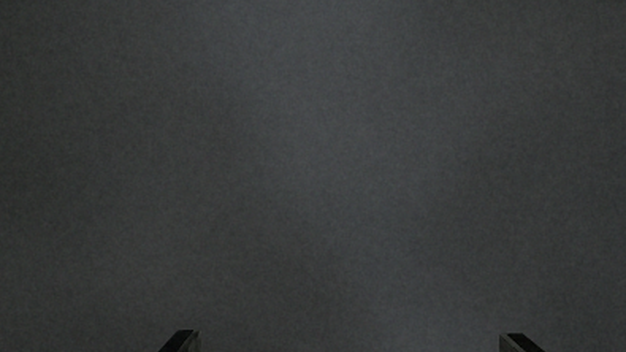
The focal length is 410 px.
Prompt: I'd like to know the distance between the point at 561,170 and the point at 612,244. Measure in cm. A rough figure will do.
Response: Around 10 centimetres

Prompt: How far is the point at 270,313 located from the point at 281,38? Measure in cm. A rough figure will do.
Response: Around 25 centimetres

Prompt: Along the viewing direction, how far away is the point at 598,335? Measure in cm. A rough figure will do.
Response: Around 41 centimetres

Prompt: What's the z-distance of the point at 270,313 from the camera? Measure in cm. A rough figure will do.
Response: Around 39 centimetres

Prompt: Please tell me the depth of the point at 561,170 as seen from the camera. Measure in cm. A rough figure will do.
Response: Around 40 centimetres

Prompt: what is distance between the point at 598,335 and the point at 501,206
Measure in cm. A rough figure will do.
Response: Around 18 centimetres

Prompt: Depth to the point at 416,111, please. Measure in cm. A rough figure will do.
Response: Around 39 centimetres

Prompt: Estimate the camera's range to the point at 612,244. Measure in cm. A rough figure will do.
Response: Around 41 centimetres

